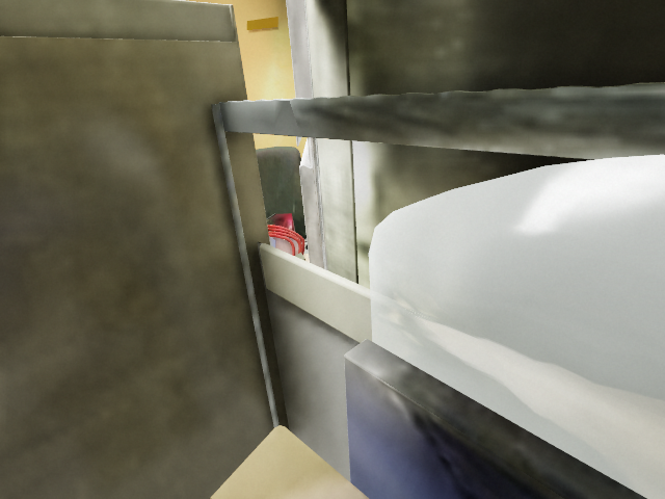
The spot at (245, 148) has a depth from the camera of 194 mm.
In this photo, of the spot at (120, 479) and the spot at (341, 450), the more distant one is the spot at (341, 450).
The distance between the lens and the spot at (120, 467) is 191 mm.
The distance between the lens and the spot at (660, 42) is 76 mm.
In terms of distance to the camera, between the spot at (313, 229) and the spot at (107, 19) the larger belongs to the spot at (313, 229).
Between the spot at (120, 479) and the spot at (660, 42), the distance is 277 mm.
